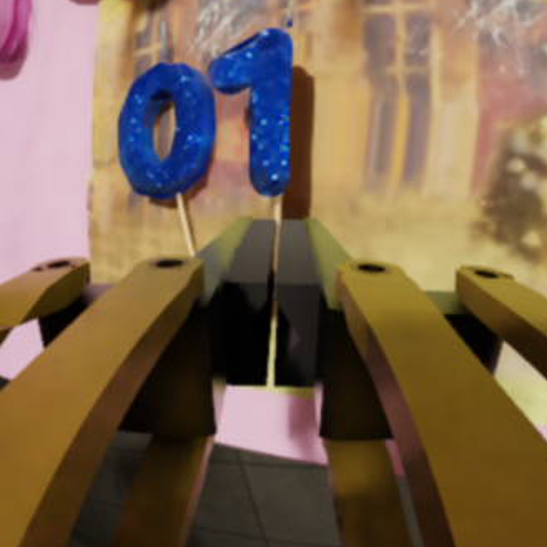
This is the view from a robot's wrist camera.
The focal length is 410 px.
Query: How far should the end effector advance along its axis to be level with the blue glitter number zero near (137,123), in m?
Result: Roughly 0.03 m.
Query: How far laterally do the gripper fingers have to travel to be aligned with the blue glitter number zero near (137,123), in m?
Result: Best guess: 0.06 m left.
